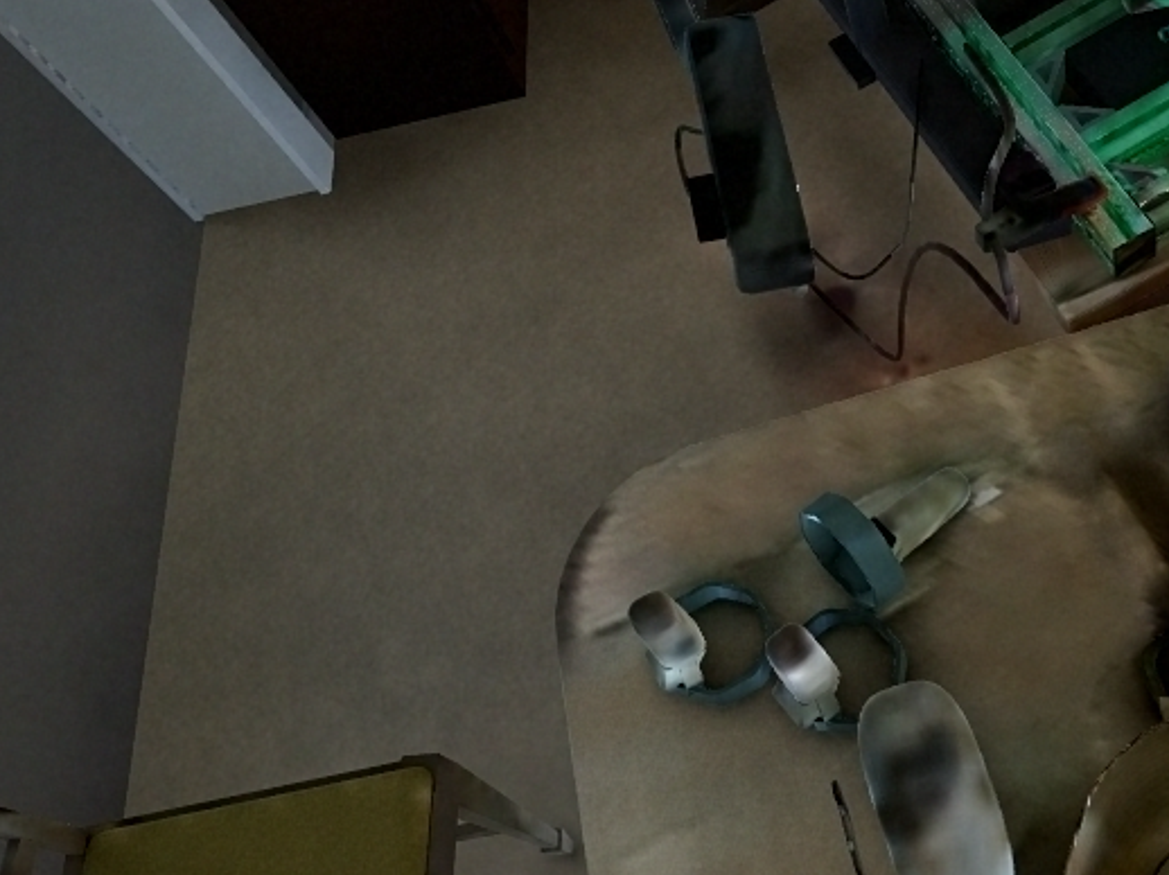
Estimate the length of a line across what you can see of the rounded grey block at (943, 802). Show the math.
Actual span ≈ 8.0 cm
Endpoints: (880, 824), (992, 786)
Apparent span = √((992 - 880)² + (824 - 786)²) = 118 px
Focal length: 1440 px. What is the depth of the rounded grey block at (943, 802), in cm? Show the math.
Depth = focal length · actual span / apparent span = 1440 · 8.0 / 118 = 97.6 cm
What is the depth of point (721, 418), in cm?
210.8
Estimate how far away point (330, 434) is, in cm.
228.6
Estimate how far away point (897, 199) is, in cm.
218.1
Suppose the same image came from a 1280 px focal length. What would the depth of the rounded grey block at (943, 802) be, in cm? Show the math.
Depth = focal length · actual span / apparent span = 1280 · 8.0 / 118 = 86.8 cm
